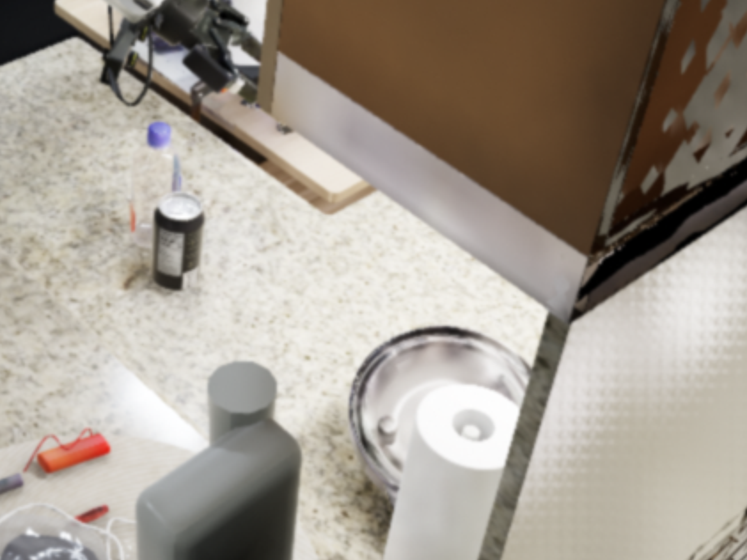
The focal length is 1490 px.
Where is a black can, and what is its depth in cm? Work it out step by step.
Location: (172, 227)
Edges: (174, 292), (180, 191)
Span in the image = √((180 - 174)² + (292 - 191)²) = 101 px
Real span ≈ 13.1 cm
Distance from the camera = focal length × real span / span in the image = 1490 × 13.1 / 101 = 193.3 cm
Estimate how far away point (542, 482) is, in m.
1.18
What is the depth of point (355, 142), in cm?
115.4
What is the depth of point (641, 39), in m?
0.91
